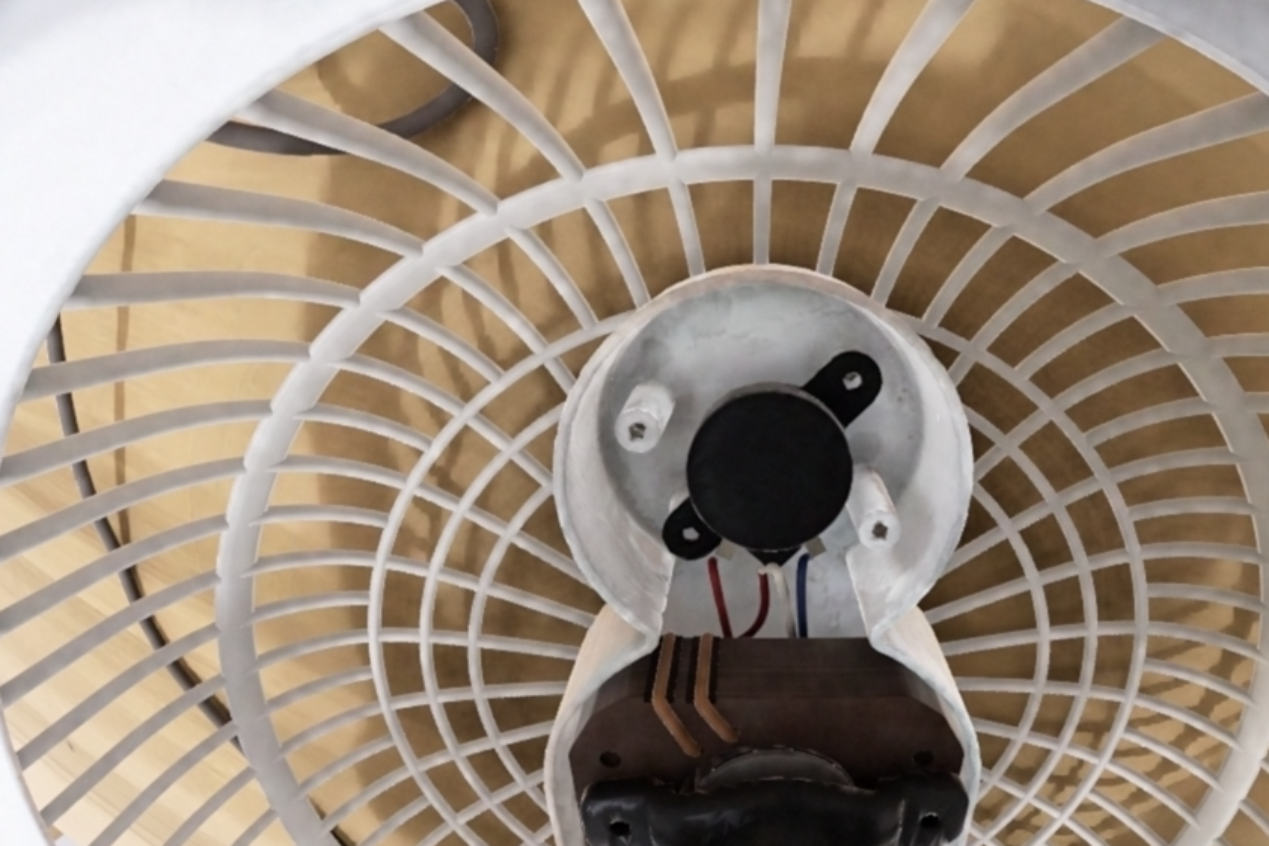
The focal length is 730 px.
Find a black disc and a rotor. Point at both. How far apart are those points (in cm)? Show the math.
Black disc: at (779, 480), depth ≈ 10.0 cm
Rotor: at (805, 815), depth ≈ 9.1 cm
Offset in the image plane ≈ 4.5 cm
Depth offset = 10.0 - 9.1 = 0.9 cm
Total distance = sqrt(offset in the image plane^2 + depth offset^2) = sqrt(4.5^2 + 0.9^2) = 4.6 cm
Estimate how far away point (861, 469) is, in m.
0.115
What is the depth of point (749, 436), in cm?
9.7
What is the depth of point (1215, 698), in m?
0.135
